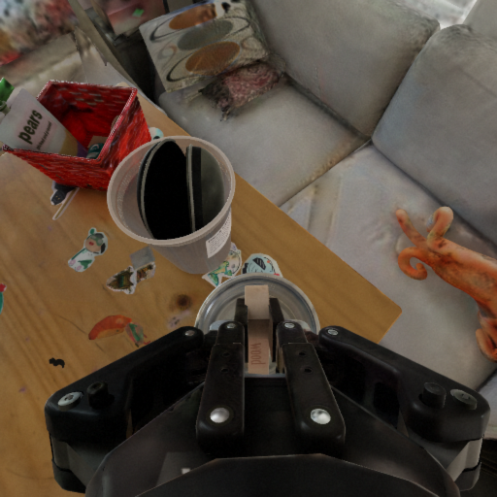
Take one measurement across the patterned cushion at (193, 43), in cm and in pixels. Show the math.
Actual size ≈ 48.9 cm
Endpoints: (152, 59), (258, 20)
Size in pixels = √((258 - 152)² + (59 - 20)²) = 113 px
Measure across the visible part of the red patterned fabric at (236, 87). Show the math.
Actual size ≈ 39.0 cm
Endpoints: (210, 105), (281, 57)
Size in pixels = √((281 - 210)² + (105 - 57)²) = 86 px
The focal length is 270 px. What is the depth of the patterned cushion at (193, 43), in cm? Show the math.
Depth = focal length · actual size / size in pixels = 270 · 48.9 / 113 = 116.8 cm
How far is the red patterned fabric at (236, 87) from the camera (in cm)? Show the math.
Depth = focal length · actual size / size in pixels = 270 · 39.0 / 86 = 122.4 cm
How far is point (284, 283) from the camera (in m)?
0.225
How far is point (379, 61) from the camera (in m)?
0.916
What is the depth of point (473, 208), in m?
0.900
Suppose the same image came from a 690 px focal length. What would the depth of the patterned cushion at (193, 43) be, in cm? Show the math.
Depth = focal length · actual size / size in pixels = 690 · 48.9 / 113 = 298.6 cm
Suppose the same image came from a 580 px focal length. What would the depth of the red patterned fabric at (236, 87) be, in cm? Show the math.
Depth = focal length · actual size / size in pixels = 580 · 39.0 / 86 = 263.0 cm
